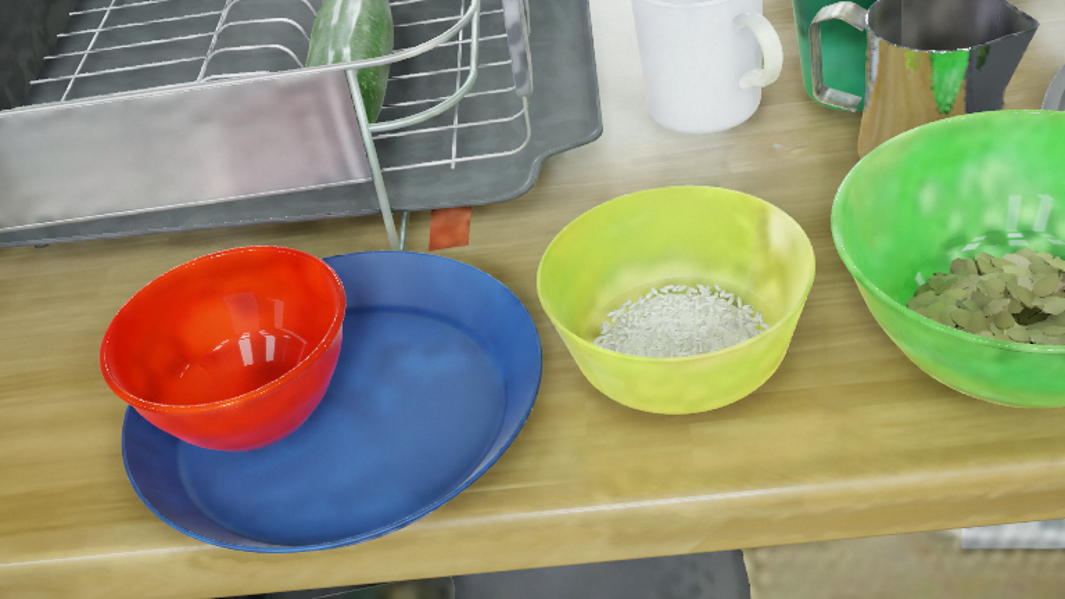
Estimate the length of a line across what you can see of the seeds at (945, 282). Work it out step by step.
Physical span ~ 2.7 cm
Edge pixels: (916, 290), (978, 274)
Apparent span = sqrt((978 - 916)**2 + (290 - 274)**2) = 64 px
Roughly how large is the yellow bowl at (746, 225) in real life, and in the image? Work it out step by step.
Physical span ~ 11.8 cm
Edge pixels: (548, 245), (790, 339)
Apparent span = sqrt((790 - 548)**2 + (339 - 245)**2) = 260 px
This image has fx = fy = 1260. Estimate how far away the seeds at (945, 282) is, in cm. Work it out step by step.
Distance = focal length * physical span / apparent span = 1260 * 2.7 / 64 = 53.2 cm
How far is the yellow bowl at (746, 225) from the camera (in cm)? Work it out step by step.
Distance = focal length * physical span / apparent span = 1260 * 11.8 / 260 = 57.2 cm
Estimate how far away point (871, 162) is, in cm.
54.9
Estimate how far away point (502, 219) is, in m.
0.672
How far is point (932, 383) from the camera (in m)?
0.535
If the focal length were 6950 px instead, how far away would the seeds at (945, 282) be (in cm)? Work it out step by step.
Distance = focal length * physical span / apparent span = 6950 * 2.7 / 64 = 293.2 cm
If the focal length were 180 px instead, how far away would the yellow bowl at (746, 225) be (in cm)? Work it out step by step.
Distance = focal length * physical span / apparent span = 180 * 11.8 / 260 = 8.2 cm
